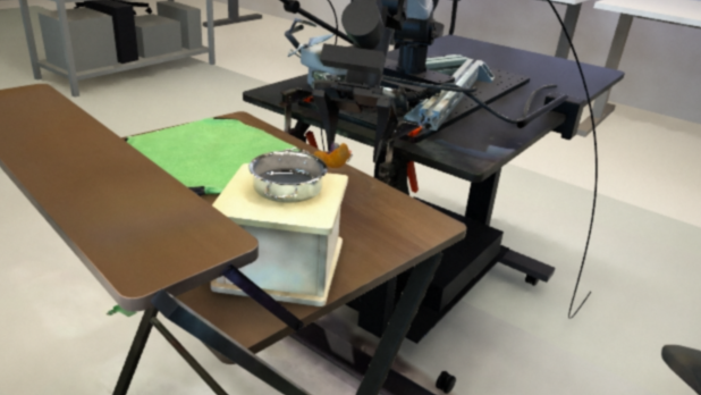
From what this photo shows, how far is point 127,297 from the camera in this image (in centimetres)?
49.8

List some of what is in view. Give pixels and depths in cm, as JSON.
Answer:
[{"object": "silver pot", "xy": [275, 167], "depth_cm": 76.2}, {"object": "orange toy", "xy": [335, 152], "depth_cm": 91.2}]

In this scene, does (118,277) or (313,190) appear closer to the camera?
(118,277)

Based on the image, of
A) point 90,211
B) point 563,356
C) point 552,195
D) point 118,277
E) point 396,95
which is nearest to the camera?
point 118,277

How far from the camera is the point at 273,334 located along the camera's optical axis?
65.2cm

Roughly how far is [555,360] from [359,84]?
118.6cm

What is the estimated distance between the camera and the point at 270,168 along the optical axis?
0.76 m

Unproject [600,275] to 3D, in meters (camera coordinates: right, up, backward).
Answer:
(0.908, -0.282, -2.053)

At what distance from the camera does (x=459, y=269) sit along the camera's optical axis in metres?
1.68

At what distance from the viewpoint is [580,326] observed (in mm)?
1797

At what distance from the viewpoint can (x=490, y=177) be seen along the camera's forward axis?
1.87m

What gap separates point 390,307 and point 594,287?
876mm

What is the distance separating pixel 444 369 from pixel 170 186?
114.5cm

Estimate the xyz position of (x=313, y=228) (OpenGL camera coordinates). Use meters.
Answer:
(-0.042, -0.036, -0.650)

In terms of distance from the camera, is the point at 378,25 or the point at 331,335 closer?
the point at 378,25

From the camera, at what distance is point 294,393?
66.8cm

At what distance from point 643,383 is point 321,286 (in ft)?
4.35

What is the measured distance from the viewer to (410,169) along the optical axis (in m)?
1.14
